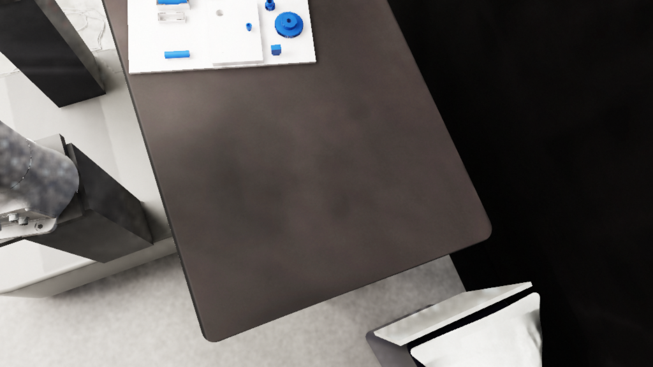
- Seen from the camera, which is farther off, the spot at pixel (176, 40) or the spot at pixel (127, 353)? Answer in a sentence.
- Of the spot at pixel (176, 40) and the spot at pixel (127, 353), the one with the larger depth is the spot at pixel (127, 353).
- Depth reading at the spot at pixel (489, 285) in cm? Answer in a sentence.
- The distance between the lens and the spot at pixel (489, 285) is 166.6 centimetres.
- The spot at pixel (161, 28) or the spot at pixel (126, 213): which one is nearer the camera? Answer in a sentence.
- Between the spot at pixel (161, 28) and the spot at pixel (126, 213), the one more in the foreground is the spot at pixel (161, 28).
